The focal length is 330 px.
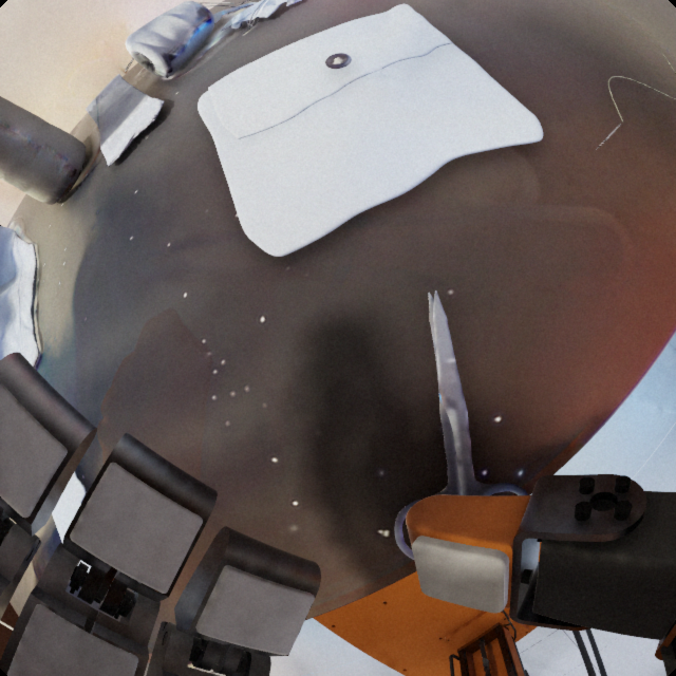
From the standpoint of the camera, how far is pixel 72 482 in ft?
0.431

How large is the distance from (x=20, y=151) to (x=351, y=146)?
0.204 metres

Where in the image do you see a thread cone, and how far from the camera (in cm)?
(57,160), 13.4 cm

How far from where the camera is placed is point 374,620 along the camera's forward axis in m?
0.629

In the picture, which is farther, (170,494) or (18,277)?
(18,277)

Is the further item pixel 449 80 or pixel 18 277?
pixel 18 277

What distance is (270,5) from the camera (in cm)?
13.6

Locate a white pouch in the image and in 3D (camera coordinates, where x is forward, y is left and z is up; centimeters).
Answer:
[398, 82], at (11.5, -2.8, 11.6)

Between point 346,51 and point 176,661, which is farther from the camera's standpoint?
point 346,51

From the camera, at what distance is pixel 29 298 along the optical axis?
0.154 meters

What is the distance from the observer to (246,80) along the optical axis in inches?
5.07

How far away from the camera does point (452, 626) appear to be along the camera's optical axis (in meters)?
0.585

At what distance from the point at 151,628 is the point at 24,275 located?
0.245m

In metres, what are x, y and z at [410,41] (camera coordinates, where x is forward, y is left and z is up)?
(0.109, -0.035, 0.144)

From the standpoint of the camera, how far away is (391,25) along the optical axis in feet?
0.369

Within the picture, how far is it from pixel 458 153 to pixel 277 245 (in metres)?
0.078

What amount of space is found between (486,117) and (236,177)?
0.110 meters

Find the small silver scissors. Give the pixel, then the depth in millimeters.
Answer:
[455, 444], 99 millimeters

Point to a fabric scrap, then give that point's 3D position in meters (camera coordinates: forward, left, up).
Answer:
(135, 109), at (0.150, 0.135, 0.153)

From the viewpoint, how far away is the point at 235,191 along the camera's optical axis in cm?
12.3

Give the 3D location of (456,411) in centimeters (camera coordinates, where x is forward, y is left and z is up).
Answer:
(10.0, -3.9, -2.4)

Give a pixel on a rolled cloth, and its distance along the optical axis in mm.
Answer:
(181, 21), 121 mm
